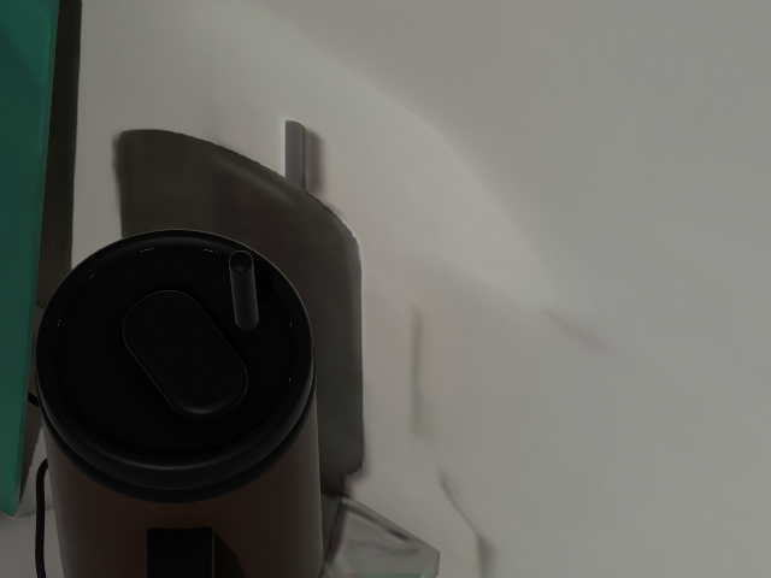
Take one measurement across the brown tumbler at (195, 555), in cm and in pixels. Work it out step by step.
Real size ≈ 9.8 cm
Edges: (62, 567), (322, 544)
Size in the image = √((322 - 62)² + (567 - 544)²) = 261 px
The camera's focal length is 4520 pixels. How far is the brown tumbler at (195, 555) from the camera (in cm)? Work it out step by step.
Depth = focal length × real size / size in the image = 4520 × 9.8 / 261 = 169.7 cm
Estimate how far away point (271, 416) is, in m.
1.592
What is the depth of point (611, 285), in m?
1.596
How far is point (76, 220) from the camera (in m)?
1.817
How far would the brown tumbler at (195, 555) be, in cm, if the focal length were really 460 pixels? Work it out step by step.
Depth = focal length × real size / size in the image = 460 × 9.8 / 261 = 17.3 cm
